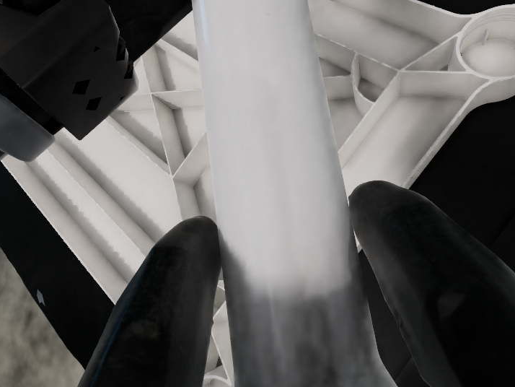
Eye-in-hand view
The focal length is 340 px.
1. Please identify which of the spot at (94,329) and the spot at (494,133) is closest to the gripper fingertips.
the spot at (494,133)
2. Should the end effector go left or right so it's aligned with the spot at (345,0)?
right
3. how far ahead of the gripper tips is the spot at (345,0) along its axis
289 millimetres
4. how far up or down should you move the gripper, in its own frame, to line up on the spot at (345,0)?
up by 61 millimetres
